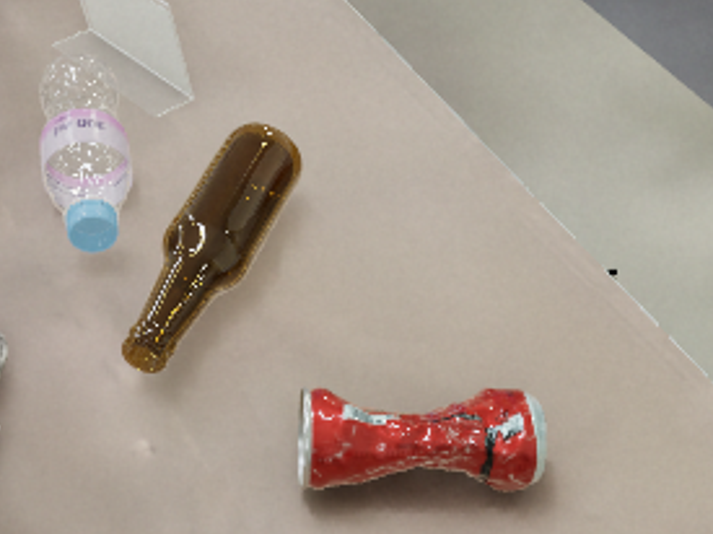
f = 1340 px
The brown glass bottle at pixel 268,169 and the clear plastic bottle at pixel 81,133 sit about 4.6 inches from each other.
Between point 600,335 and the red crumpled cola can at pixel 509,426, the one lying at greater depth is point 600,335.
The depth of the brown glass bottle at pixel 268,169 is 32.6 inches.
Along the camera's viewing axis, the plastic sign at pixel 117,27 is 38.9 inches out.
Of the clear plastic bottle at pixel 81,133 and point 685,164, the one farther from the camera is point 685,164.
